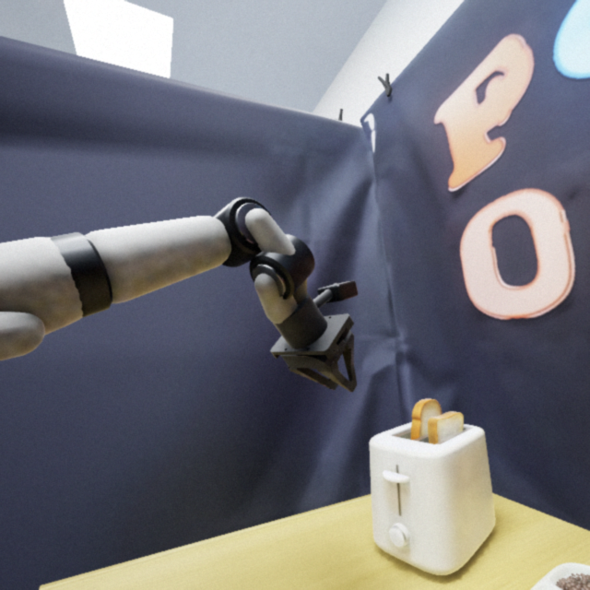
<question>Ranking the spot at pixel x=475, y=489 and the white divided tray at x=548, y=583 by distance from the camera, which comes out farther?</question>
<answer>the spot at pixel x=475, y=489</answer>
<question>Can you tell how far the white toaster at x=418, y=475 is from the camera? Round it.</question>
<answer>~0.45 m</answer>
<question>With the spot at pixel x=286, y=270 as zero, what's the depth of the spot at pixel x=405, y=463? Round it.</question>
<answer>~0.14 m</answer>
